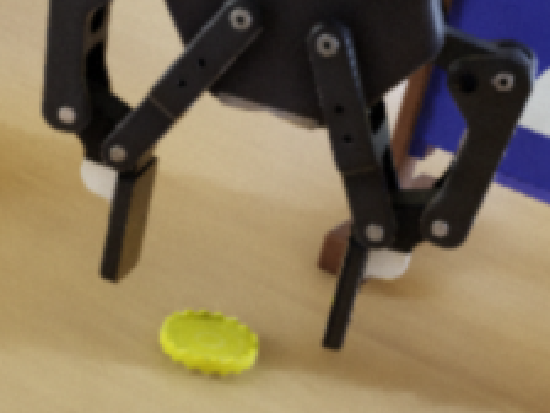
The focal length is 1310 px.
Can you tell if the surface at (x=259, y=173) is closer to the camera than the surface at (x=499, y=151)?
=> nope
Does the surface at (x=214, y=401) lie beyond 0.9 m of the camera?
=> nope
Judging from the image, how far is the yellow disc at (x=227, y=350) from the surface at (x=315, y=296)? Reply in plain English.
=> It comes to 0.068 m.
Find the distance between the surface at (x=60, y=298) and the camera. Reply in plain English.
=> It's 0.436 m away.
